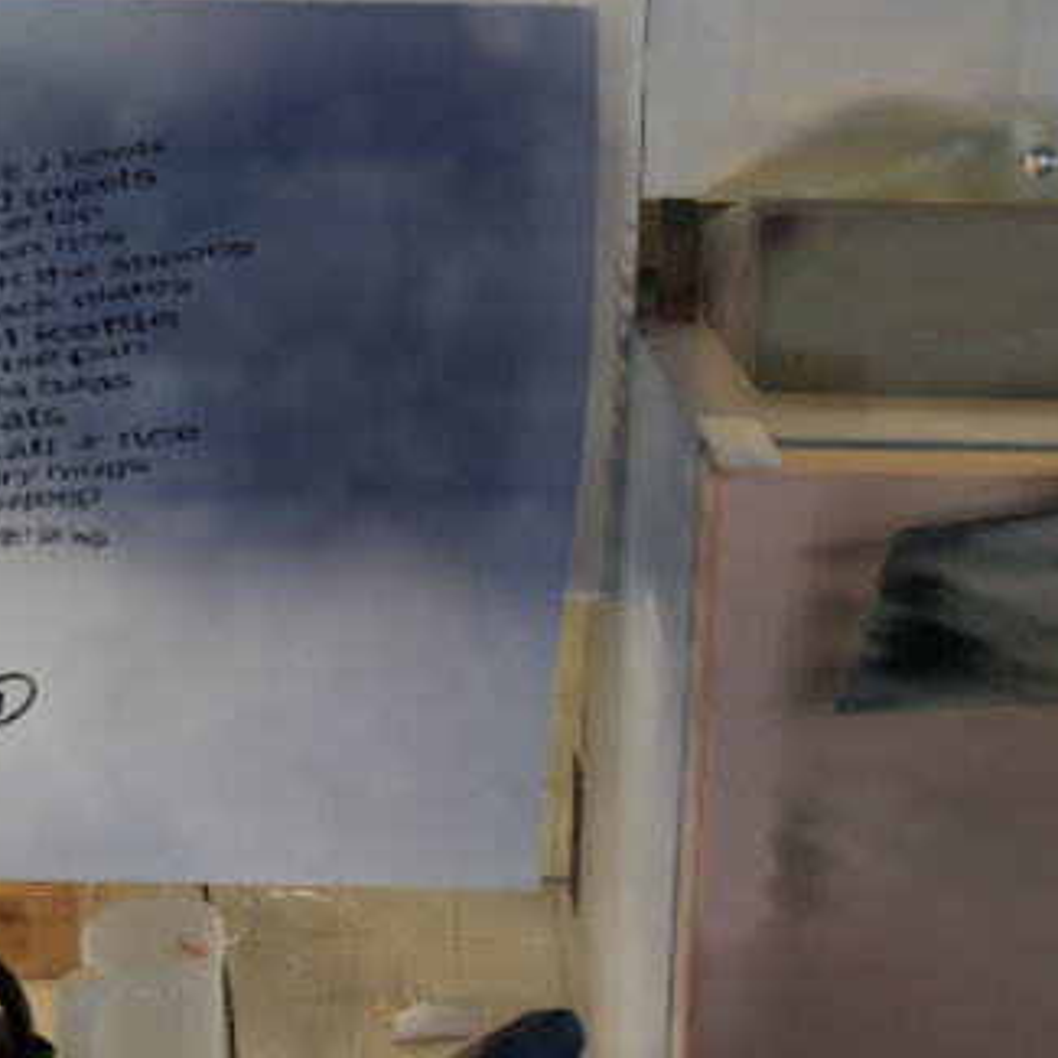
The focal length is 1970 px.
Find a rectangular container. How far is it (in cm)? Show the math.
Position in the image: (978, 297)
Endpoints: (911, 396), (916, 202)
Size in the image = sqrt((916 - 911)**2 + (396 - 202)**2) = 194 px
True size ~ 14.7 cm
Distance = focal length * true size / size in the image = 1970 * 14.7 / 194 = 149.3 cm
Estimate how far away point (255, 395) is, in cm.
180.1
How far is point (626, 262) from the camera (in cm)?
177.3
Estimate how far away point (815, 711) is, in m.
1.305
